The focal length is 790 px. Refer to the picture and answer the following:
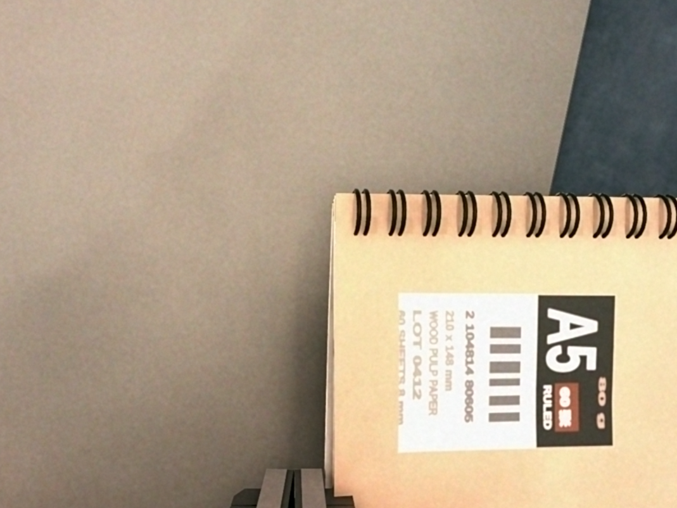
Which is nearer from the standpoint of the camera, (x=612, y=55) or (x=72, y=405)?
(x=72, y=405)

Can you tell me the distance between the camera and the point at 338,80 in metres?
0.240

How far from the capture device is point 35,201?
0.732 feet

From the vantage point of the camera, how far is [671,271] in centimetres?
19.8

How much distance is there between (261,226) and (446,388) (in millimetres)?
79

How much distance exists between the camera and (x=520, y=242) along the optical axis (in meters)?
0.193

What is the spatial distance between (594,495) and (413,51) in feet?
0.450

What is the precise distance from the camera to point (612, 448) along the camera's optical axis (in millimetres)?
197

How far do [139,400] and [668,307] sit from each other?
0.482 ft

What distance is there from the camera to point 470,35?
0.814 ft

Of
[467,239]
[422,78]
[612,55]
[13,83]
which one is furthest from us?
[612,55]

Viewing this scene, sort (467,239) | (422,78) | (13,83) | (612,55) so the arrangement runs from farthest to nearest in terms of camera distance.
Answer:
1. (612,55)
2. (422,78)
3. (13,83)
4. (467,239)

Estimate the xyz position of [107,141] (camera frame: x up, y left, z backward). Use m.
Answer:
(0.033, 0.067, -0.227)

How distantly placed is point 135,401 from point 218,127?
8.5cm

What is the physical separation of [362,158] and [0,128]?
0.106m

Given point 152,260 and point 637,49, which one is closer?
point 152,260

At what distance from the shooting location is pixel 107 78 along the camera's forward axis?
0.743 feet

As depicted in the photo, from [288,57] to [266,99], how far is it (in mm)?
14

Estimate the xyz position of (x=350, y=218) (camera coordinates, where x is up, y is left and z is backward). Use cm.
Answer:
(0.8, -0.3, -18.6)

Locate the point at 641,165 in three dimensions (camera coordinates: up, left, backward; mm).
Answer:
(31, -105, -277)

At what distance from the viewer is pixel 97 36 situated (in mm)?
226

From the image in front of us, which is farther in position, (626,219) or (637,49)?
(637,49)

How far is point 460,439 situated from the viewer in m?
0.190
